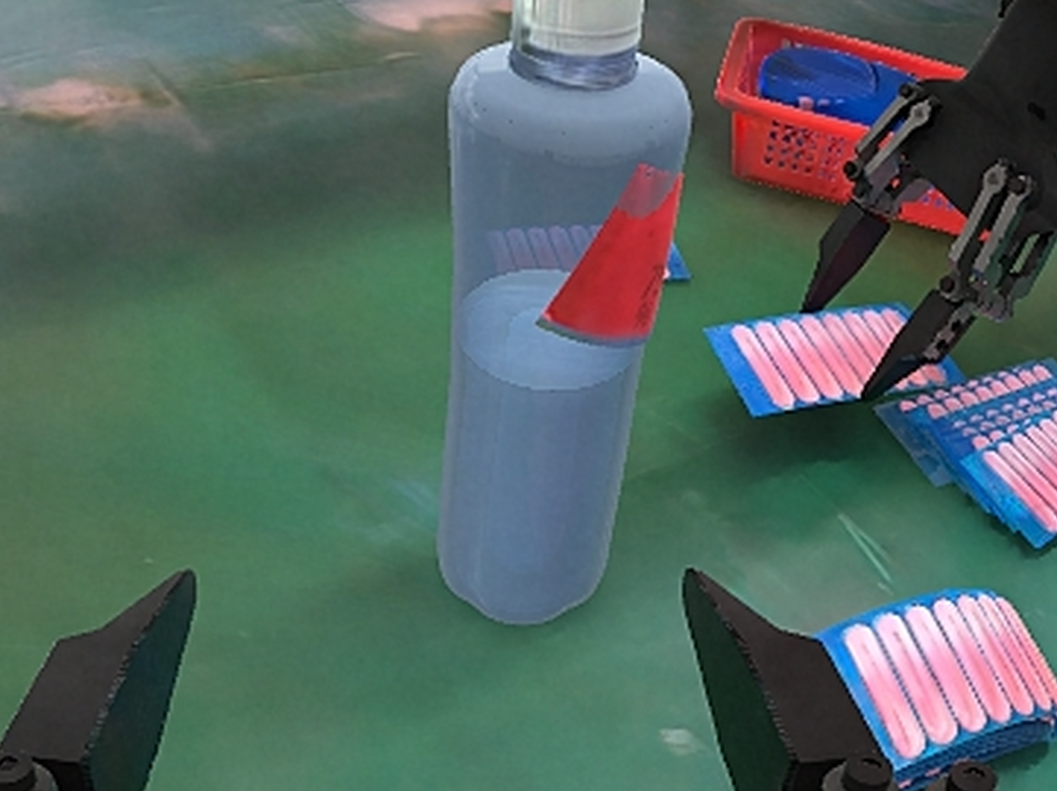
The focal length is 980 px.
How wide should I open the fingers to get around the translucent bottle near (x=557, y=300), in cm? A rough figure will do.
Approximately 6 centimetres

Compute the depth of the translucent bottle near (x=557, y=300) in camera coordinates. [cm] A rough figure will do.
Approximately 25 centimetres

